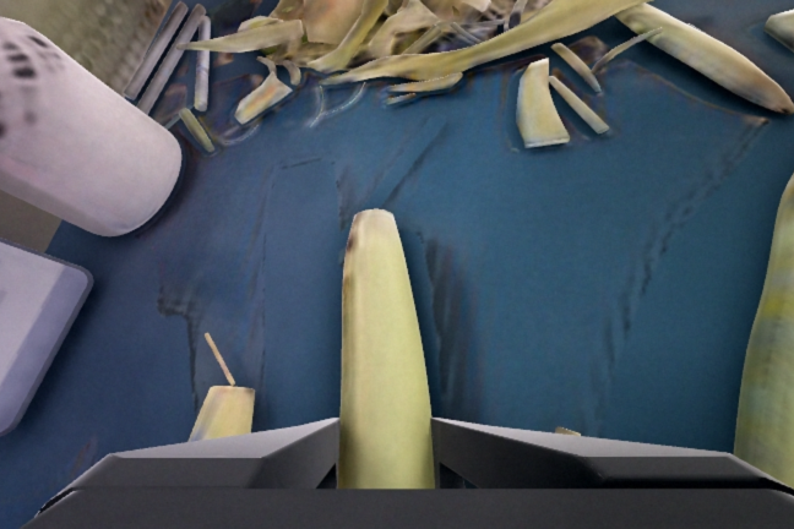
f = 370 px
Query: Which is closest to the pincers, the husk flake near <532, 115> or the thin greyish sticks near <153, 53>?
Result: The husk flake
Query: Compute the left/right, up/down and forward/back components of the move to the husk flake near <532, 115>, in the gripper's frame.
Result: Right by 0.059 m, up by 0.108 m, forward by 0.037 m
